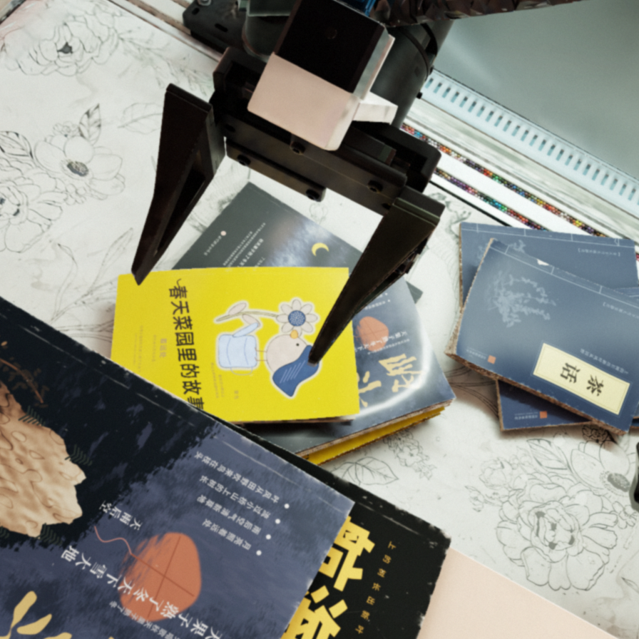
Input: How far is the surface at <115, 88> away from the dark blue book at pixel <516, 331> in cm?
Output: 48.7 cm
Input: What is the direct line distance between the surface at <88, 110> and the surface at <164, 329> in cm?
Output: 28.7 cm
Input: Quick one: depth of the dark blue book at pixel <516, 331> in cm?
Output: 81.2 cm
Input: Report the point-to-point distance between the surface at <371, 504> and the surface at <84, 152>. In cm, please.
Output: 64.7 cm
